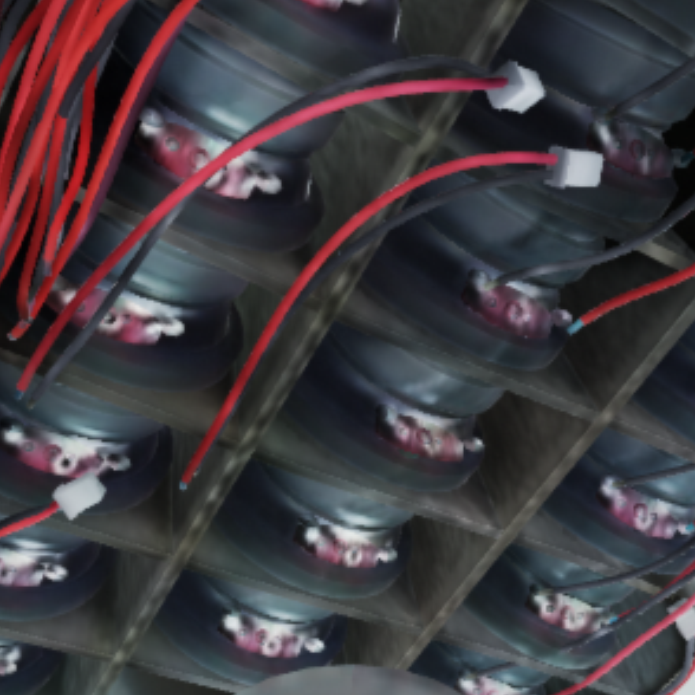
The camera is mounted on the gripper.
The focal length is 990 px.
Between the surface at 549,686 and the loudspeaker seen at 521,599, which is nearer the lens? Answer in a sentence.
When the loudspeaker seen at 521,599 and the surface at 549,686 are compared by distance to the camera, the closer is the loudspeaker seen at 521,599.
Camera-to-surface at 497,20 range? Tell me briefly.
The scene depth at the surface at 497,20 is 5.9 inches.
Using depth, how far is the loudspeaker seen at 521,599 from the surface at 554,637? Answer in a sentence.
The actual distance between the loudspeaker seen at 521,599 and the surface at 554,637 is close to 0.5 inches.
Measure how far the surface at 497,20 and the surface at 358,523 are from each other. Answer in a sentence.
The surface at 497,20 and the surface at 358,523 sit about 4.0 inches from each other.
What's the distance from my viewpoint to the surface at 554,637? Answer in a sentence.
From the lens, the surface at 554,637 is about 9.0 inches away.
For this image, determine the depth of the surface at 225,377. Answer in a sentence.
Looking through the camera, the surface at 225,377 is about 7.9 inches away.
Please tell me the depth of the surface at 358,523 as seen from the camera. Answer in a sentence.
The surface at 358,523 lies at roughly 8.1 inches from the camera.
